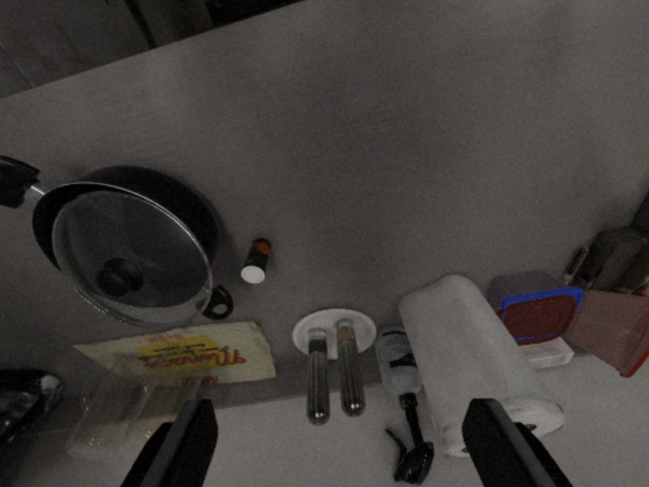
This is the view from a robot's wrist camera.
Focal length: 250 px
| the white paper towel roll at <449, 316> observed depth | 52 cm. |
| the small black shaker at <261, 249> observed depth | 47 cm. |
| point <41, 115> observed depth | 37 cm. |
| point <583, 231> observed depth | 52 cm. |
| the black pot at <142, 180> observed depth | 36 cm. |
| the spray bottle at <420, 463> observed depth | 47 cm. |
